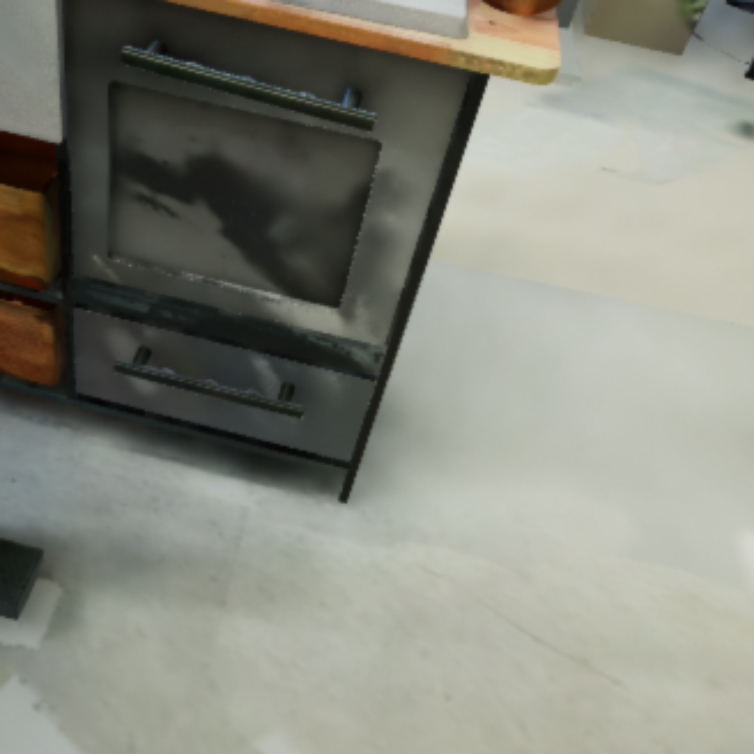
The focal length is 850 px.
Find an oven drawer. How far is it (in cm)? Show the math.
Location: (129, 352)
Opposite edges: (73, 346), (362, 419)
Size in pixels = sqrt((362 - 73)**2 + (419 - 346)**2) = 298 px
True size ~ 32.6 cm
Depth = focal length * true size / size in pixels = 850 * 32.6 / 298 = 93.0 cm
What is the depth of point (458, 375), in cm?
120.4
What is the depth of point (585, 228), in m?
1.524
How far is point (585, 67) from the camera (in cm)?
203.4
